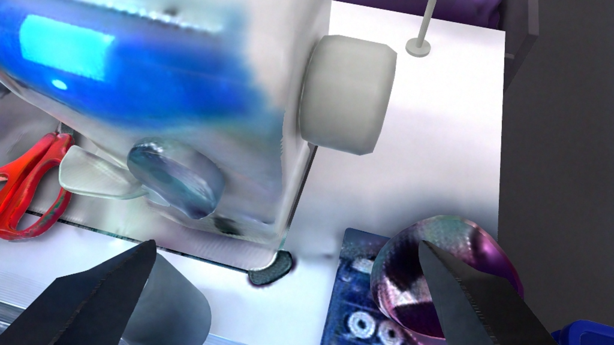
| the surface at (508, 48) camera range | 24.7 inches |
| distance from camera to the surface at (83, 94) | 9.7 inches |
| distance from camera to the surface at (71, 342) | 3.6 inches |
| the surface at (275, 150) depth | 9.7 inches |
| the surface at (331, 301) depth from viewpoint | 13.9 inches |
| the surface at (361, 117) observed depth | 9.7 inches |
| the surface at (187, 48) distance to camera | 8.8 inches |
